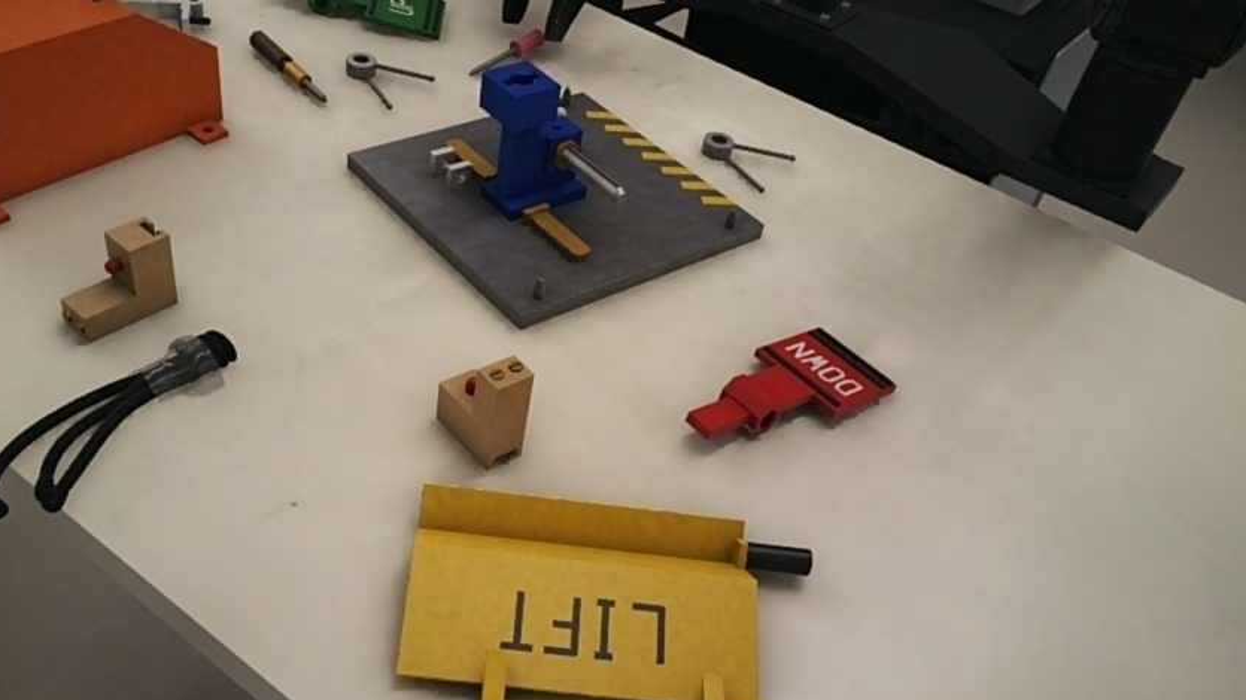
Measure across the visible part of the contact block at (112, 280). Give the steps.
Actual size ≈ 6.7 cm
Edges: (61, 304), (171, 254)
Size in the image = √((171 - 61)² + (304 - 254)²) = 121 px
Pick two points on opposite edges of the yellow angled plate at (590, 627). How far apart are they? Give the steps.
Actual size ≈ 16.6 cm
Edges: (405, 605), (758, 647)
Size in the image = √((758 - 405)² + (647 - 605)²) = 355 px
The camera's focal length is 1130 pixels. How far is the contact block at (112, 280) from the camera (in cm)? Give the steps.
Depth = focal length · actual size / size in the image = 1130 · 6.7 / 121 = 62.6 cm
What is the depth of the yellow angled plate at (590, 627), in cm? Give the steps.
Depth = focal length · actual size / size in the image = 1130 · 16.6 / 355 = 52.8 cm
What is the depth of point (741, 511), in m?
0.614
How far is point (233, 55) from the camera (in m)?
0.892
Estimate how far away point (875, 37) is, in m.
1.015
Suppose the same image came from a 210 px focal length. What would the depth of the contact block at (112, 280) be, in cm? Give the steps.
Depth = focal length · actual size / size in the image = 210 · 6.7 / 121 = 11.6 cm
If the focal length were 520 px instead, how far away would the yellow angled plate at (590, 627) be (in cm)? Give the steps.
Depth = focal length · actual size / size in the image = 520 · 16.6 / 355 = 24.3 cm
